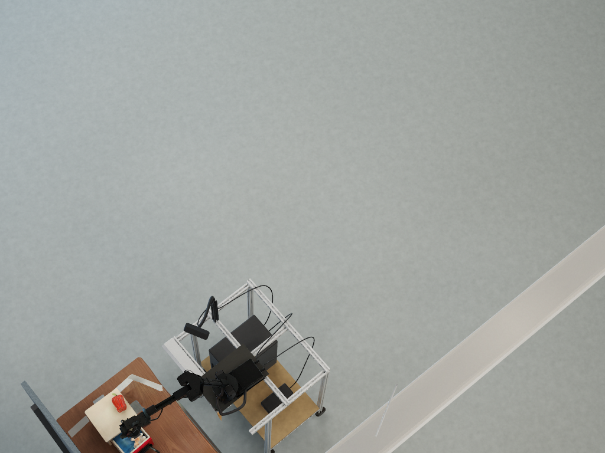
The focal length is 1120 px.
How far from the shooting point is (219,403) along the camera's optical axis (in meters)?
4.327

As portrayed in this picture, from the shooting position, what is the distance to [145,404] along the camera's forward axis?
432.5 centimetres

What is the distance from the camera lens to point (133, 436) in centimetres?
404.1

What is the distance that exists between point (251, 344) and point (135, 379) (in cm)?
56.2

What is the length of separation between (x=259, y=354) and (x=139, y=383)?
56.2cm

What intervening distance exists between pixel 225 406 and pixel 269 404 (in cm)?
56.7

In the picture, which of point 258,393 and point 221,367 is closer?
point 221,367

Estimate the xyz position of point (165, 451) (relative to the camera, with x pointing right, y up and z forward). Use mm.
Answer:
(-524, -860, 4253)

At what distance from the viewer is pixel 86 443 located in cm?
425.4

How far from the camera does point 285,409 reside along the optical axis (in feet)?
16.061

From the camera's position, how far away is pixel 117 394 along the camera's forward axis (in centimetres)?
423.3

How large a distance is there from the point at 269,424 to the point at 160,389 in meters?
0.450

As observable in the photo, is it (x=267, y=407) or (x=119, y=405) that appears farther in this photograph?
(x=267, y=407)

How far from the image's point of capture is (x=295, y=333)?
4469 millimetres

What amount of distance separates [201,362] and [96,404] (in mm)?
827

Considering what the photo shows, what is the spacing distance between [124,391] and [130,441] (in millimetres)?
214

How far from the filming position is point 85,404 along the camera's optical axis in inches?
169.92

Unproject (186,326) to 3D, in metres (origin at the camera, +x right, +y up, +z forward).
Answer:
(-0.420, -0.364, 4.055)

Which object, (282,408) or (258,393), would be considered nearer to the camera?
(282,408)

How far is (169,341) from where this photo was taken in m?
4.427

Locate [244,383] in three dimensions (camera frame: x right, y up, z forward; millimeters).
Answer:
(-226, -610, 4323)
